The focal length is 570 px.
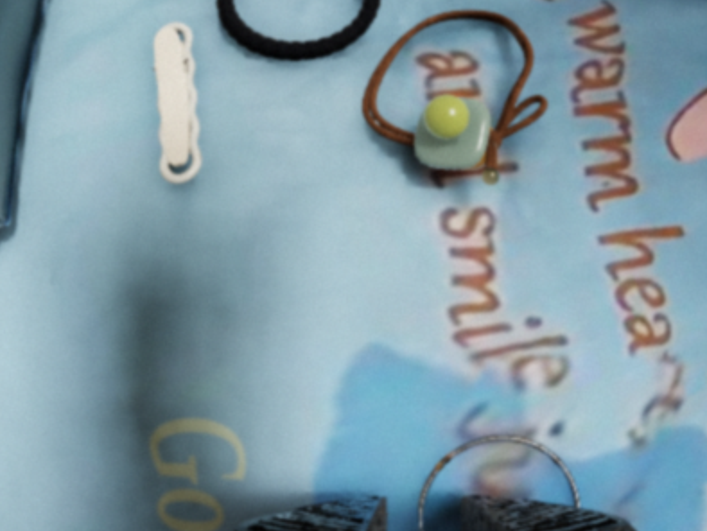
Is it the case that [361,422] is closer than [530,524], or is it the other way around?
[530,524]

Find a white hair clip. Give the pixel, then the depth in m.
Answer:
[171,63], 0.169 m

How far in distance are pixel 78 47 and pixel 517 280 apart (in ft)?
0.558

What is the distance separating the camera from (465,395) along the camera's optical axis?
0.153 m

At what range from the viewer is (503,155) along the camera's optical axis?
16.8cm

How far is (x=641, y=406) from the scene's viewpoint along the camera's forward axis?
5.66 inches

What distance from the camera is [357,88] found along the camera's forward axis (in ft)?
0.581

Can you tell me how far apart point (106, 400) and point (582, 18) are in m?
0.191

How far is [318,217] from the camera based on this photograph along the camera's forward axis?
167 millimetres

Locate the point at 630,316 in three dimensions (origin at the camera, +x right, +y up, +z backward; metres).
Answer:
(0.078, -0.014, -0.148)

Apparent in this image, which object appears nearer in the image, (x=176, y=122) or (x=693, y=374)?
(x=693, y=374)

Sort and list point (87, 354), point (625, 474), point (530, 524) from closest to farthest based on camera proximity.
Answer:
1. point (530, 524)
2. point (625, 474)
3. point (87, 354)

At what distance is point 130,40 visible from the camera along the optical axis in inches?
7.06

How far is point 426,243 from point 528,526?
0.086 meters

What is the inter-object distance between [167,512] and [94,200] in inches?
3.92

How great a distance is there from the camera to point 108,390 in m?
0.158

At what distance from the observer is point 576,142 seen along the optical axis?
0.536 feet

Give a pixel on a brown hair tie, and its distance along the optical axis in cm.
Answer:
(449, 144), 15.0 cm

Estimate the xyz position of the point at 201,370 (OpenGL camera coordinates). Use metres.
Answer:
(-0.044, -0.030, -0.159)
